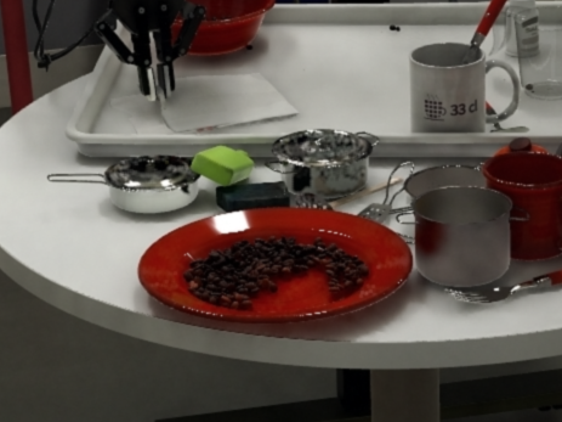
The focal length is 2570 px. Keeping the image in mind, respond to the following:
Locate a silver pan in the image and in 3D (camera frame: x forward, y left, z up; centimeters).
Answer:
[338, 183], at (260.7, -5.8, 2.8)

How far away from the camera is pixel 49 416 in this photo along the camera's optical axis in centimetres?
377.8

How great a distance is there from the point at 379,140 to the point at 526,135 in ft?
0.503

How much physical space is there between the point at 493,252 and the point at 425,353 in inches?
5.55

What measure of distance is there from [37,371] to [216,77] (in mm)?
1110

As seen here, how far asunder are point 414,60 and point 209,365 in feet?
4.184

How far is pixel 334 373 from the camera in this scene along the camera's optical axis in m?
3.873

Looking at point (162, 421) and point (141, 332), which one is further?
point (162, 421)

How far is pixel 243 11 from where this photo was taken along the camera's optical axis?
3.089m

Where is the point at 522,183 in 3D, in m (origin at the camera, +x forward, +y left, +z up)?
(2.511, -0.236, 0.027)

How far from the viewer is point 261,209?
2.535m

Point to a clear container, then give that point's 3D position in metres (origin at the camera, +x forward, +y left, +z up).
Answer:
(545, 67), at (2.818, -0.290, 0.157)

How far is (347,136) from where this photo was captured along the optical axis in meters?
2.667

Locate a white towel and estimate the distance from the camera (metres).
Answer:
[240, 93], 2.870 metres

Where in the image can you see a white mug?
(454, 85)

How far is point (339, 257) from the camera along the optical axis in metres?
2.455

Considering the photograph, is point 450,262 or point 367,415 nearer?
point 450,262

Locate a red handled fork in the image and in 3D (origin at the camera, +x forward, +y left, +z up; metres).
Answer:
(493, 296), at (2.383, -0.197, -0.079)

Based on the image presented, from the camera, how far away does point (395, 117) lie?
281.1 centimetres

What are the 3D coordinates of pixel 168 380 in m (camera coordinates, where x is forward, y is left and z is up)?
(3.874, 0.170, -0.255)

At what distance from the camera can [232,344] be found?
2.343m

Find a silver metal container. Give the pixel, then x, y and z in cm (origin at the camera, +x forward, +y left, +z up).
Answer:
(481, 234), at (238.1, -18.6, -2.1)

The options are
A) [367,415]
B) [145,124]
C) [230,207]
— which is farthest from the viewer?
[367,415]
